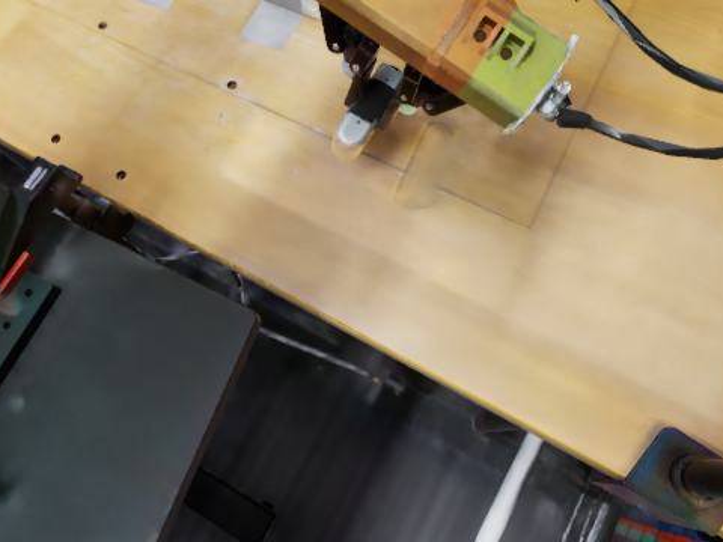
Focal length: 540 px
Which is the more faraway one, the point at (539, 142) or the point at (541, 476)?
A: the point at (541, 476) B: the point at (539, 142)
A: the point at (541, 476)
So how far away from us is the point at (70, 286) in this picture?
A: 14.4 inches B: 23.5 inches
A: 14.4 inches
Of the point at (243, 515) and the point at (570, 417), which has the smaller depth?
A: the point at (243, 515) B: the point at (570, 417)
B: the point at (570, 417)
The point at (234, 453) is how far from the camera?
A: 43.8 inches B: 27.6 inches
A: 43.8 inches
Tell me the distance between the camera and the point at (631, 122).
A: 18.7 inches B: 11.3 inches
A: 18.7 inches
